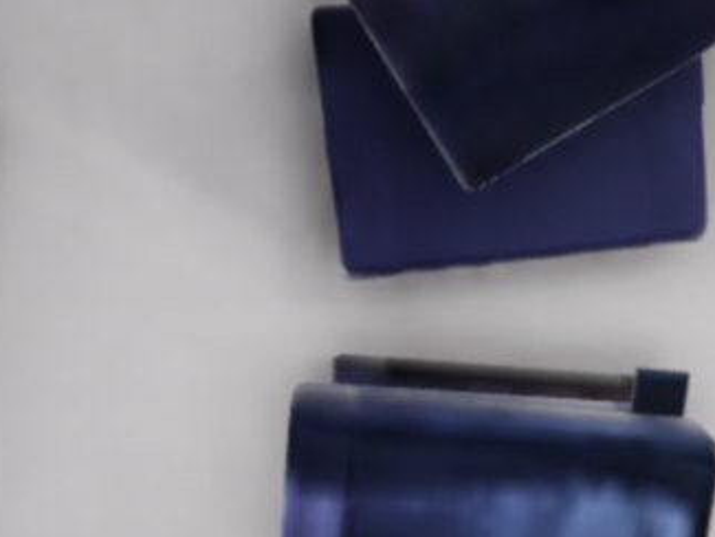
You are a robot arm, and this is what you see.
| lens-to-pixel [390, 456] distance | 0.138 m |
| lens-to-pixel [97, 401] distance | 0.180 m |
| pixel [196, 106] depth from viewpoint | 0.171 m |
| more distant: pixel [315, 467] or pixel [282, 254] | pixel [282, 254] |
